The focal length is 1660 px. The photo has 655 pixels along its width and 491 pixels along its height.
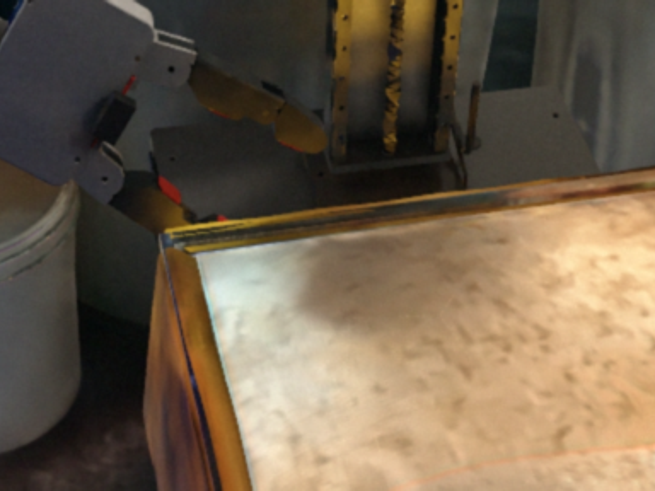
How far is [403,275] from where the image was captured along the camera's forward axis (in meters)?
1.431

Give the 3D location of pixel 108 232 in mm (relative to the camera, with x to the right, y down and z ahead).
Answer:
(-295, -17, 2230)

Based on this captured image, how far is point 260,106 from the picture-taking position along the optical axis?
1493mm

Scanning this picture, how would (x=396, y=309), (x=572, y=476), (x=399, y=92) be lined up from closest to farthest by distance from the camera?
(x=572, y=476)
(x=396, y=309)
(x=399, y=92)

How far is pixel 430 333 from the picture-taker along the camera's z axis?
1.380 m

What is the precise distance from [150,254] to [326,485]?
3.345 feet

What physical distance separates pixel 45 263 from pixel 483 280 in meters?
0.724

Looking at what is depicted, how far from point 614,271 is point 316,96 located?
705mm

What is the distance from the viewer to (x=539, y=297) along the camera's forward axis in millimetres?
1415

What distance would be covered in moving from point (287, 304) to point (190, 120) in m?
0.719

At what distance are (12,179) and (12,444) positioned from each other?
0.367 metres

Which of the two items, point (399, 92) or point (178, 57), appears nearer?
point (178, 57)

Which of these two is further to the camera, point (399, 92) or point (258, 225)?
point (399, 92)

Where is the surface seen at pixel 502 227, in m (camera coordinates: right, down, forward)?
(0.156, -0.016, 1.482)

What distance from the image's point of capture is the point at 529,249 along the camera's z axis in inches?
57.46

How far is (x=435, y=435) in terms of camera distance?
51.04 inches

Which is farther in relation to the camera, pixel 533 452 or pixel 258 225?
pixel 258 225

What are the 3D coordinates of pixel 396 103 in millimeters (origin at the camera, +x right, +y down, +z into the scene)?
(77, -158, 1842)

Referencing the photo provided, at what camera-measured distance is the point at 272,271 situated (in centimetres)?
143.1

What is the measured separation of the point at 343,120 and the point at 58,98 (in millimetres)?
449

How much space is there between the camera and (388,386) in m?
1.334

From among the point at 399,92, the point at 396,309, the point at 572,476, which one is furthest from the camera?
the point at 399,92

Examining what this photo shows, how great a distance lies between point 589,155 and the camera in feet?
6.496
